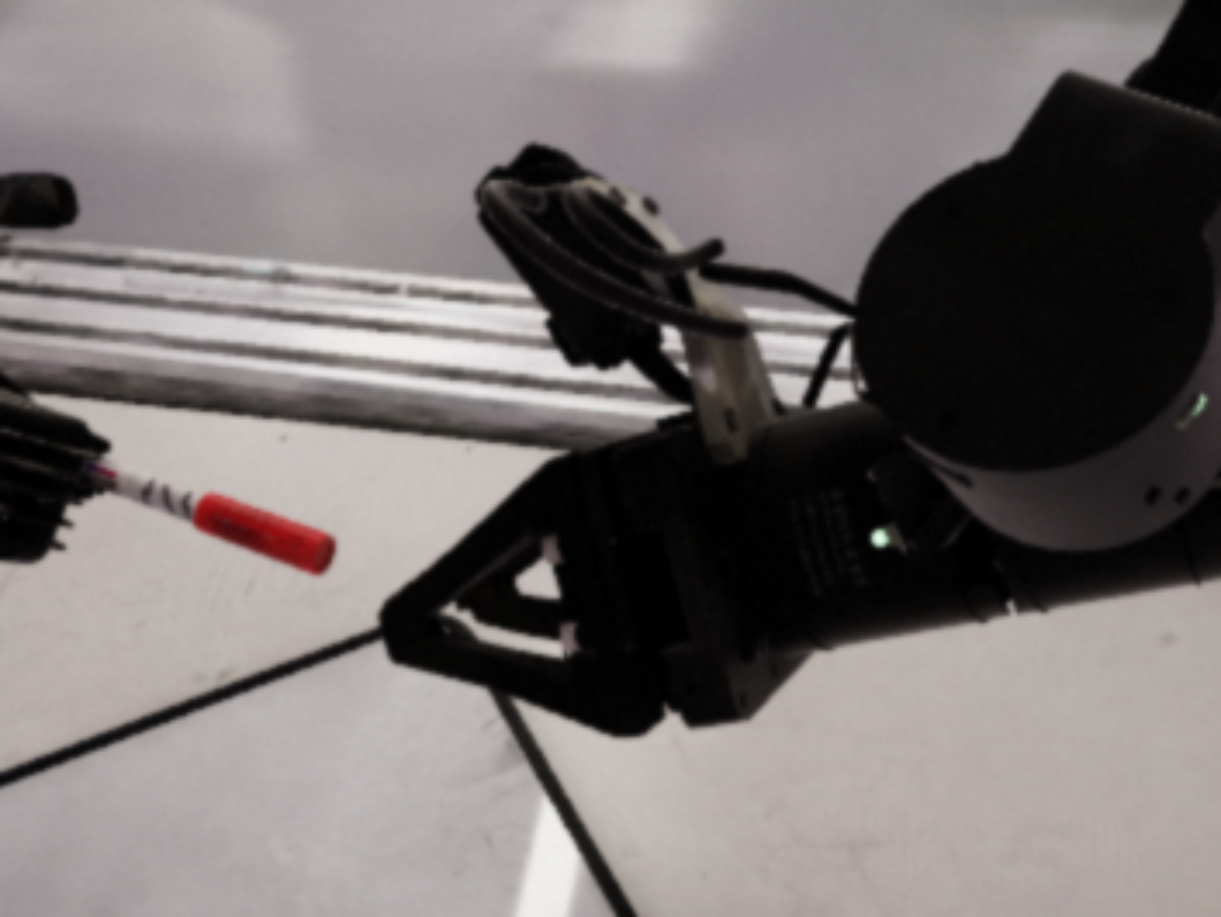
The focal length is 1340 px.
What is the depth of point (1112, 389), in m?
0.211
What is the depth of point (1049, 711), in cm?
50.2
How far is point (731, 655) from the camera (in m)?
0.294
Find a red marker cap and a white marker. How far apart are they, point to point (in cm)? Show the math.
Red marker cap: at (230, 524), depth ≈ 38.8 cm
White marker: at (119, 482), depth ≈ 40.5 cm
Difference across the image ≈ 3.9 cm
Depth difference = 40.5 - 38.8 = 1.7 cm
Total distance = √(difference across the image² + depth difference²) = √(3.9² + 1.7²) = 4.3 cm
